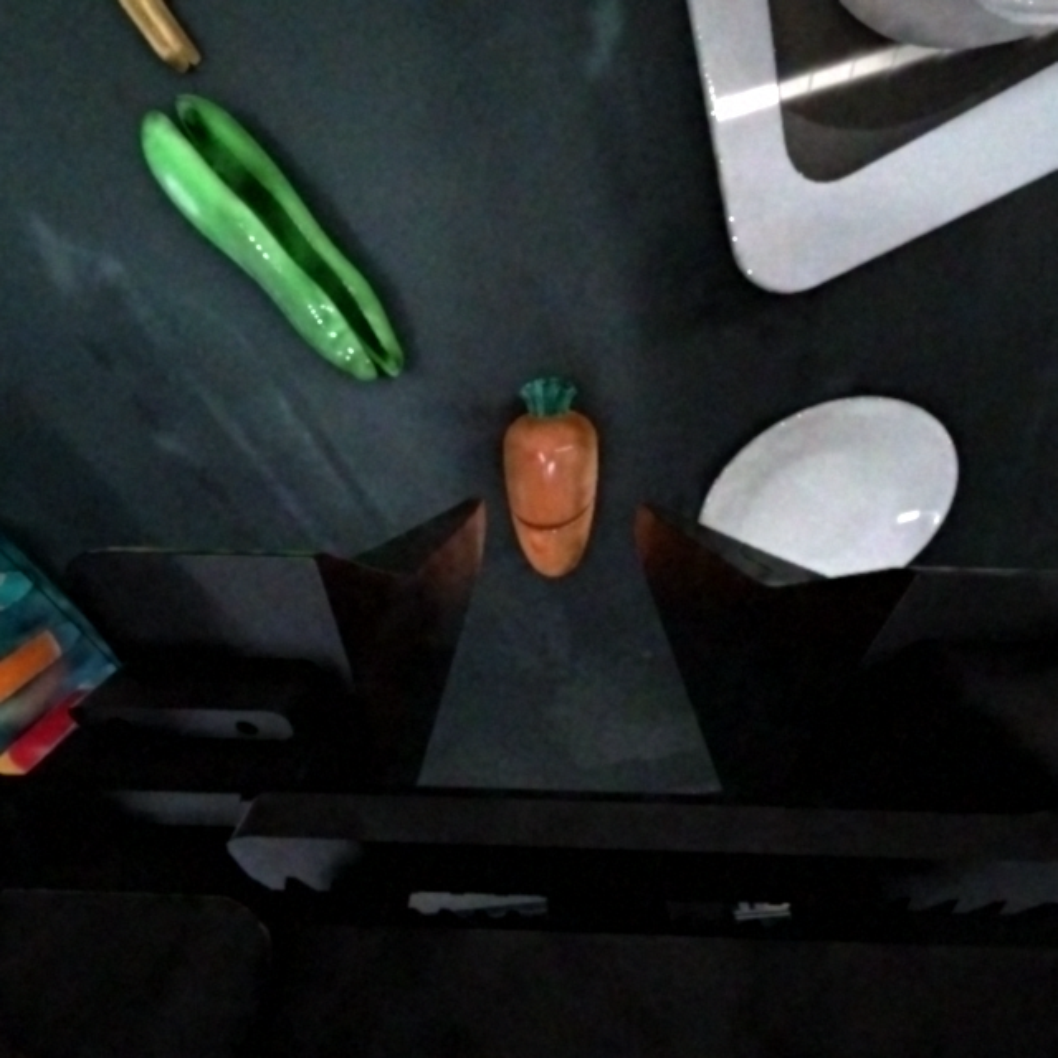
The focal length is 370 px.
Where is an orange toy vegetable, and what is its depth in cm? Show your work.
Pixel: (536, 453)
Edge pixels: (550, 382), (550, 530)
Apparent size = 530 − 382 = 148 px
Actual size ≈ 5.1 cm
Depth = focal length × actual size ÷ apparent size = 370 × 5.1 ÷ 148 = 12.7 cm
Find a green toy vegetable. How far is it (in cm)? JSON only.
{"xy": [212, 210], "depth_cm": 10.7}
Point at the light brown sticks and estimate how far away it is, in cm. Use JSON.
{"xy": [162, 32], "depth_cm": 9.9}
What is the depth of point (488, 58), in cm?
10.4
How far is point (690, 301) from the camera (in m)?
0.130
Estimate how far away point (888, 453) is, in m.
0.149
